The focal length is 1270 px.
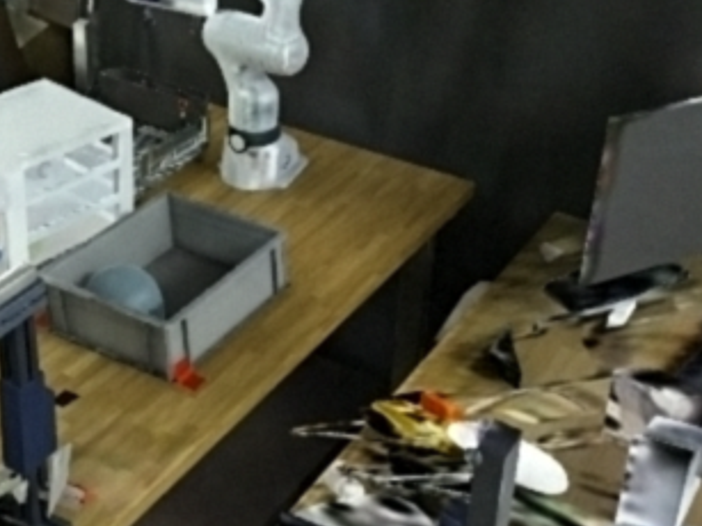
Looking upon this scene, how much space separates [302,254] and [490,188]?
0.588 metres

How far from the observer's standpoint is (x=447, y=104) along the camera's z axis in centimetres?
296.6

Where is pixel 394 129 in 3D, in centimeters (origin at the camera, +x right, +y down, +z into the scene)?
(10.6, -32.6, 307.5)

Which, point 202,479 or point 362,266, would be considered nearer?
point 362,266

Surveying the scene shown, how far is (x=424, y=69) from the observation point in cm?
295.8

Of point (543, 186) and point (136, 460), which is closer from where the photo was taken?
point (136, 460)

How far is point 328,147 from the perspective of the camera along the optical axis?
3076mm

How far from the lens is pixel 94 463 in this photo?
2070 millimetres

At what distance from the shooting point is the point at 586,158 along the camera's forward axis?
113.69 inches

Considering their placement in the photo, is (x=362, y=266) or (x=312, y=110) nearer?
(x=362, y=266)

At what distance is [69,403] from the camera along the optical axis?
86.36 inches

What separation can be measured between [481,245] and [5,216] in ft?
4.063

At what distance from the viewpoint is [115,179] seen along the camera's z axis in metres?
2.504

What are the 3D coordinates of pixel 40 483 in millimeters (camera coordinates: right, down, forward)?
(-451, 319, 1863)

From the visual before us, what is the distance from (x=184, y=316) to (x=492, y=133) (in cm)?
102.4

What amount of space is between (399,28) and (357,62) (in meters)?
0.151

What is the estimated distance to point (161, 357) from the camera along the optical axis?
7.392ft

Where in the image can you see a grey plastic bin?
(193, 243)
